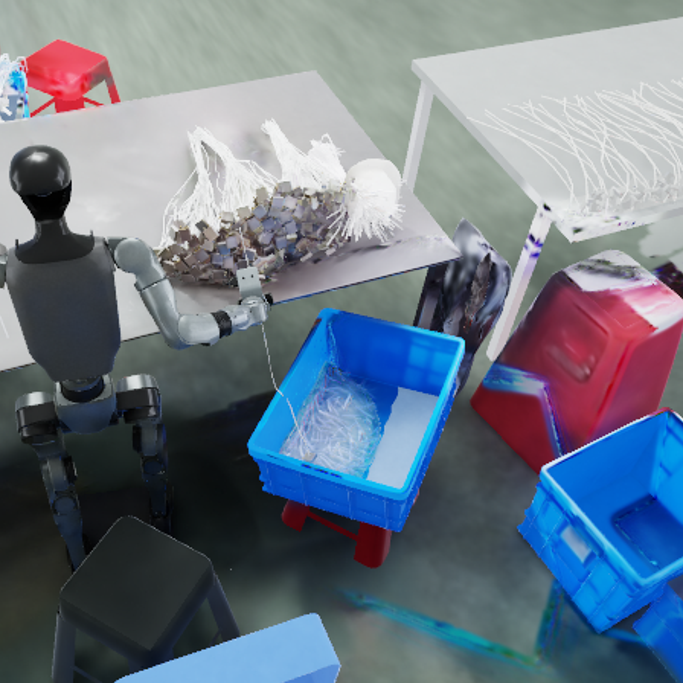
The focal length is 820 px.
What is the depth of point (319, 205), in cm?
207.6
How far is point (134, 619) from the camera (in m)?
1.831
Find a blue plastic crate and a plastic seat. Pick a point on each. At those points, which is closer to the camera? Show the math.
Blue plastic crate: at (372, 349), depth: about 237.3 cm
Plastic seat: at (136, 572), depth: about 190.4 cm
Comparison: 190.4 < 237.3
Answer: plastic seat
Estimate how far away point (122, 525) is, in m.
1.981
